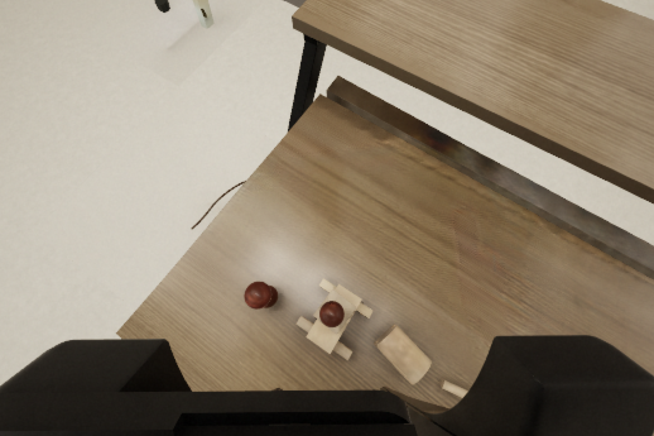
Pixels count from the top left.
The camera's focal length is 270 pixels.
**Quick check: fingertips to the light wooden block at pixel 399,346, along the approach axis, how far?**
~12.2 centimetres.

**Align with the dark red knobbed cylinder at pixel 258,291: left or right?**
Left.

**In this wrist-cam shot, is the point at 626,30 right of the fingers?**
Yes.

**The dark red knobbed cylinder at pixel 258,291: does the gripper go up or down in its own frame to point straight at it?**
Down.

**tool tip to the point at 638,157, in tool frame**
Right by 26.1 centimetres / up by 10.9 centimetres / forward by 12.7 centimetres.

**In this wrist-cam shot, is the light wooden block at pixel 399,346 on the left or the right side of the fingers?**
Right.

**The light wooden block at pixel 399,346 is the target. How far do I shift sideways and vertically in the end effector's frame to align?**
Right by 7.0 centimetres / down by 8.0 centimetres.

